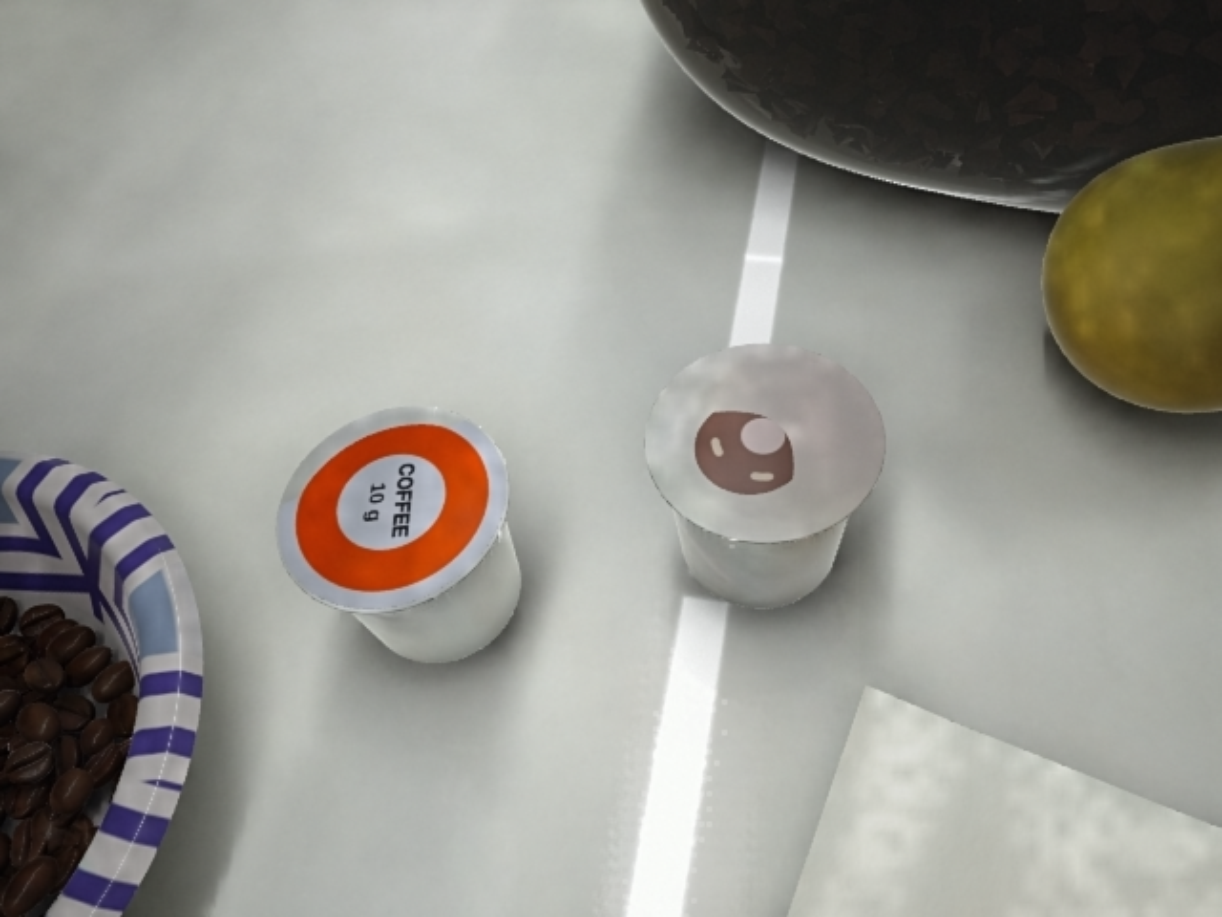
<question>8 centimeters wide hole, the creamer cup at <737, 421> pass or not
Return JSON.</question>
<answer>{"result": true}</answer>
<question>How much distance lies between the creamer cup at <737, 421> and the coffee bean at <35, 725>, point to point? Give it in centimetres. Return JSON.</question>
<answer>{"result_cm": 17.3}</answer>
